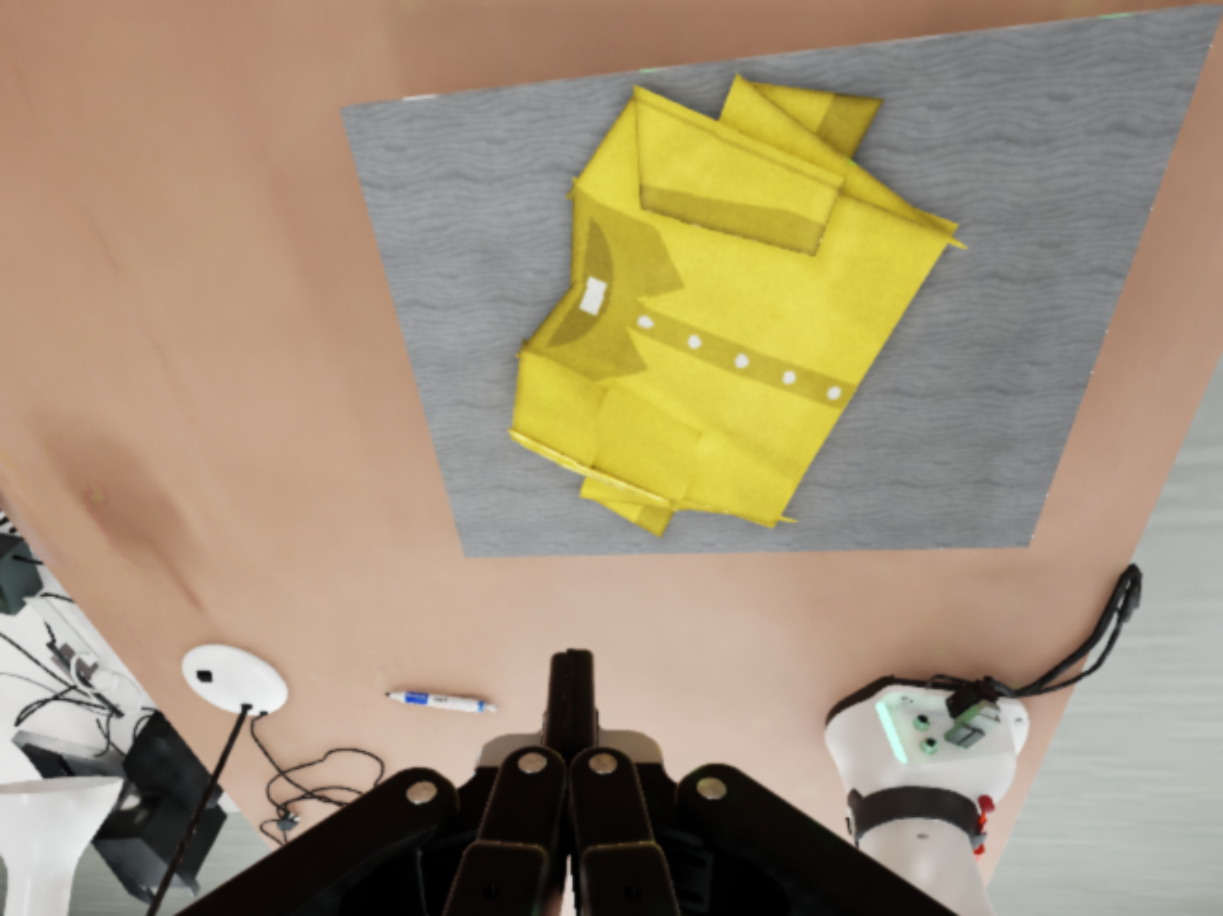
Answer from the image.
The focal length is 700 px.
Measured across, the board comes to 48.3 cm.
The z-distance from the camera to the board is 38.8 cm.
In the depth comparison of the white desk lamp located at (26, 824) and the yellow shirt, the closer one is the yellow shirt.
